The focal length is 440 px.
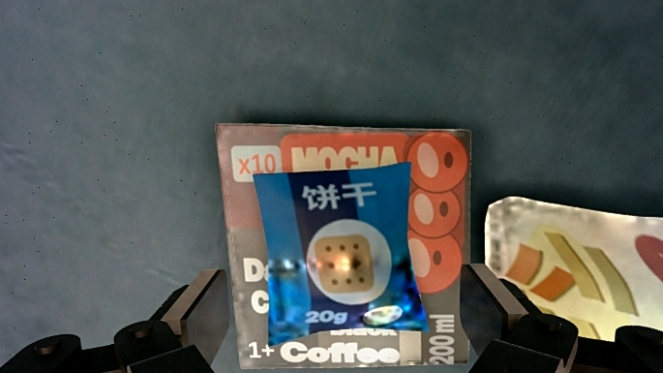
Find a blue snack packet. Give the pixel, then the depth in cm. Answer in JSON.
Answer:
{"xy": [316, 257], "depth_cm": 19.3}

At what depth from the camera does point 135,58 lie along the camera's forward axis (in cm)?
21.5

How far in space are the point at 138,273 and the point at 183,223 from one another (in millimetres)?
39

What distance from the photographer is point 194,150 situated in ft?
0.730

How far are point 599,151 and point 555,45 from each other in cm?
5.7

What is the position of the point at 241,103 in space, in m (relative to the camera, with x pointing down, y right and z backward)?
(-0.041, -0.045, -0.217)

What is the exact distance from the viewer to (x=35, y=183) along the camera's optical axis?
0.749ft

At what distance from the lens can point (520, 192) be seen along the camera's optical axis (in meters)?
0.222

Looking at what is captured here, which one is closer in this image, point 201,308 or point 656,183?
point 201,308

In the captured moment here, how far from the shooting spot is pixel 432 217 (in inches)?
7.73

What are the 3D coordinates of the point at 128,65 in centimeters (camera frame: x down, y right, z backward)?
(-5.9, -10.0, -21.5)

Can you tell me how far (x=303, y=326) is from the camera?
0.664 feet

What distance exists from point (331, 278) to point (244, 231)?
4.5cm

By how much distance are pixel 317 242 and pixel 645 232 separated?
14.6 centimetres

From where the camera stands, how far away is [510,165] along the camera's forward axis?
0.219 metres

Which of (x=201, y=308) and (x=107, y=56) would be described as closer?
(x=201, y=308)

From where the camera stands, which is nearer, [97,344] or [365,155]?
[365,155]

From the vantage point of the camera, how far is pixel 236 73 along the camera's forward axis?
0.214 meters
